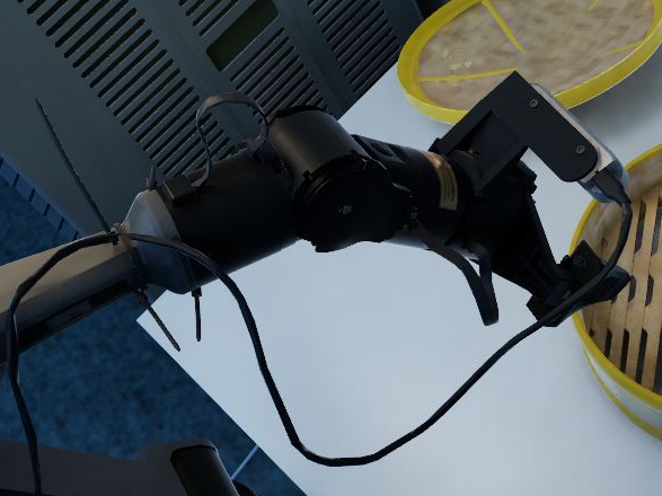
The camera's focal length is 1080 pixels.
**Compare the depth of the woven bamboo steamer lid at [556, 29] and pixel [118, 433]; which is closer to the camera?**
The woven bamboo steamer lid at [556, 29] is nearer the lens.

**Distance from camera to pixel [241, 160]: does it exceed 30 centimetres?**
yes

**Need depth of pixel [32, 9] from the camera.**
About 102.9 centimetres.

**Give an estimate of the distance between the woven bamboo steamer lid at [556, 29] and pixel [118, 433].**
Looks like 121.7 centimetres.

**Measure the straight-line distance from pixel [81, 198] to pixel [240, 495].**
Around 49.2 centimetres.

